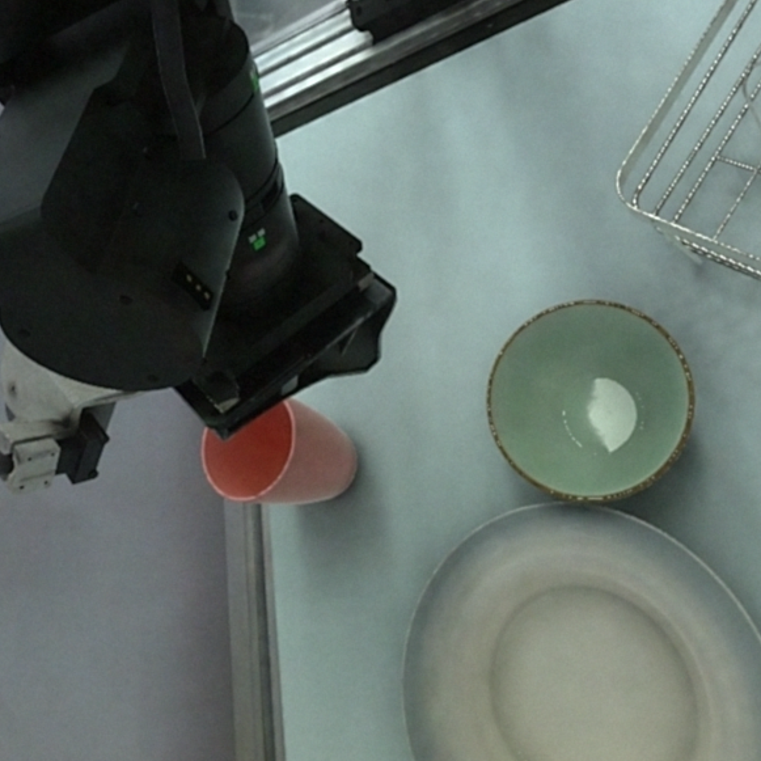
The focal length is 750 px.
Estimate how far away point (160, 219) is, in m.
0.199
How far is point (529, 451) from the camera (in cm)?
47.6
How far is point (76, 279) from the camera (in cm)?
18.5
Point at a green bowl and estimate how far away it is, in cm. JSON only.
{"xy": [630, 387], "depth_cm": 48.6}
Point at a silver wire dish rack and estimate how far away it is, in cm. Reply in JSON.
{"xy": [669, 229], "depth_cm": 41.0}
